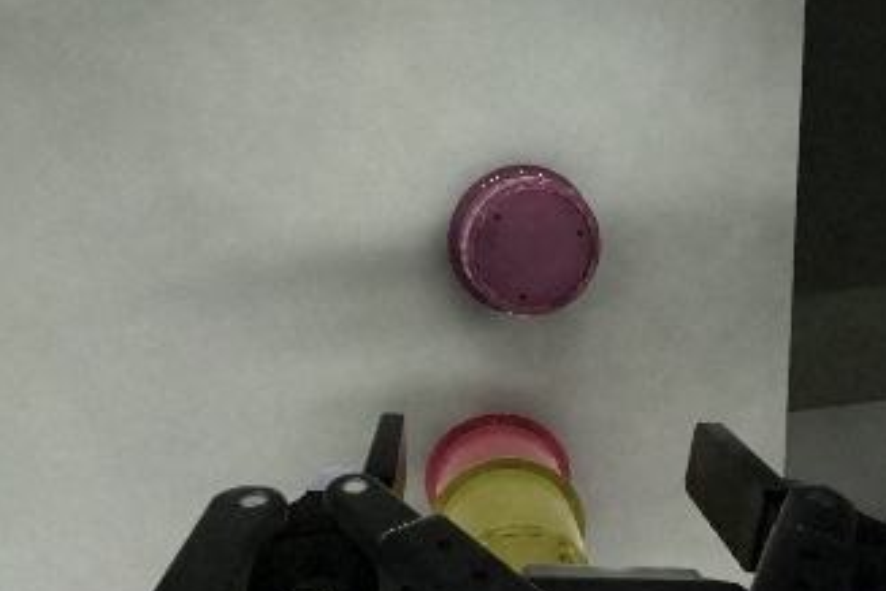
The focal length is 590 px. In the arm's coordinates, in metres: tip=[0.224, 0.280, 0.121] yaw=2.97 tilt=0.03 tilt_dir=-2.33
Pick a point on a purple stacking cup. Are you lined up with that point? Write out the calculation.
Purple stacking cup: pixel (521, 253)
Spot straight below the gripper: (504, 347)
Error right in the image ≈ -0.002 m
Error up in the image ≈ 0.046 m
Image right, in the arm's axes = (cos(yaw), sin(yaw)) = (cos(2.97), sin(2.97)) = (-0.985, 0.171)
Image up, in the arm's axes = (-sin(yaw), cos(yaw)) = (-0.171, -0.985)
Move = error right × image right + error up × image up = -0.002 × (-0.985, 0.171) + 0.046 × (-0.171, -0.985) = (-0.006, -0.046) m
Goal = tip + move = (0.224, 0.280) + (-0.006, -0.046) = (0.218, 0.234) m
Distance to move = √((-0.006)² + (-0.046)²) = 0.046 m
Lined up (within 0.02 m)? 0.046 ≥ 0.02, so no
